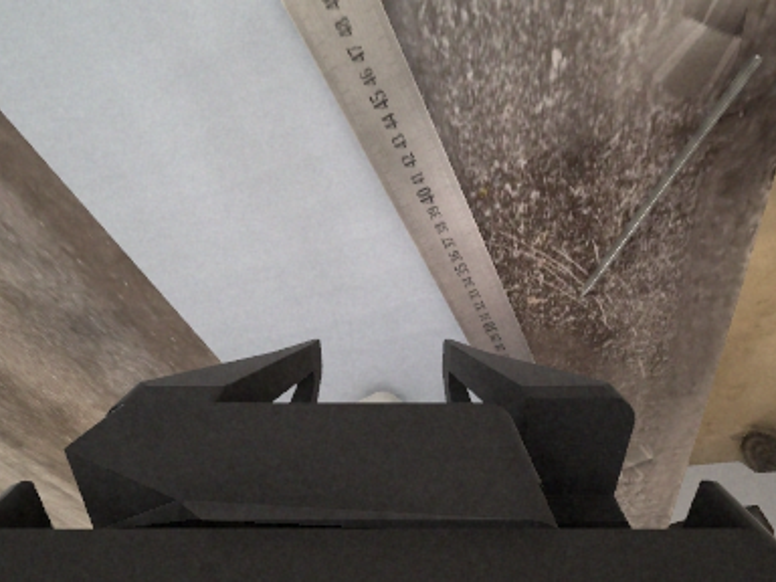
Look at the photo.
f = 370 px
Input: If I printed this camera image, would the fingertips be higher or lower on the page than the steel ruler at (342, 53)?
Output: lower
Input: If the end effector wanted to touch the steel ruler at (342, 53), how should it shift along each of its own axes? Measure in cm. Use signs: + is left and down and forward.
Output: [1.7, -11.3, 5.5]
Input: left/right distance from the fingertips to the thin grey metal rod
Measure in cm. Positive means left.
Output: -14.1
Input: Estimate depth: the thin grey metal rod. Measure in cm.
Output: 17.4
